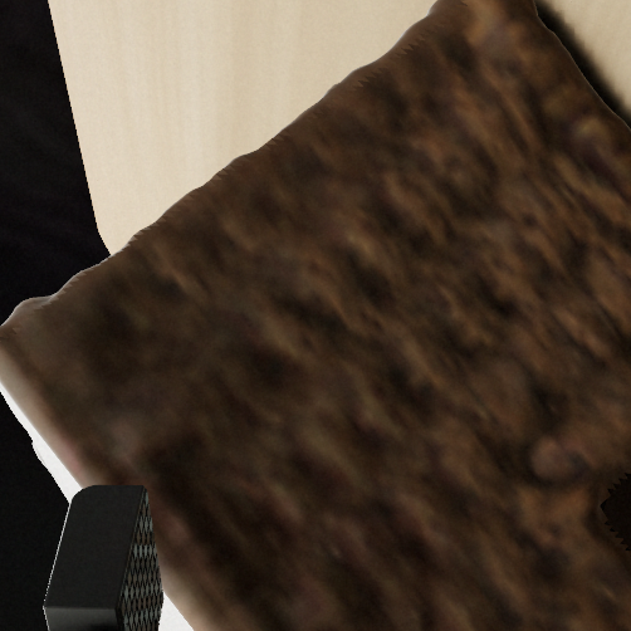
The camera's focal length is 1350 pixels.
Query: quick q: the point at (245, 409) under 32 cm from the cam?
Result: Yes.
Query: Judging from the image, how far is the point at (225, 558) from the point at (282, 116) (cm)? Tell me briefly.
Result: Around 23.3 cm, point to point.
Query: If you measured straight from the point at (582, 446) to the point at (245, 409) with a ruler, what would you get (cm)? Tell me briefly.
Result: Looks like 6.2 cm.
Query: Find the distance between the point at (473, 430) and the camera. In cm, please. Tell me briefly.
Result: 24.3 cm, roughly.
